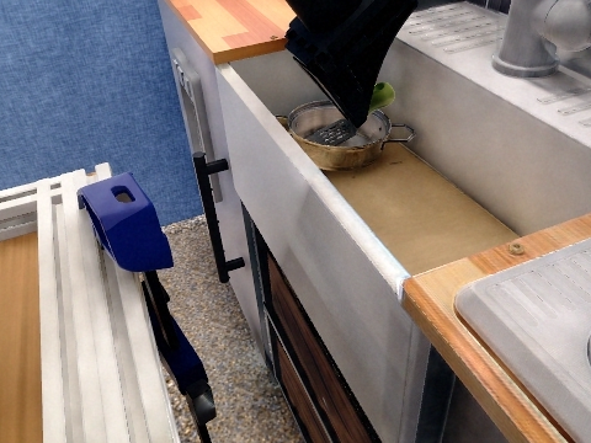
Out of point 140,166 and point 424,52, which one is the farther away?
point 140,166
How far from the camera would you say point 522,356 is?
19.1 centimeters
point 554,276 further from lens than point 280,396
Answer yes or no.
no
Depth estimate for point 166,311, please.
23.5 centimeters
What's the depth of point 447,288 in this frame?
23.3 centimeters
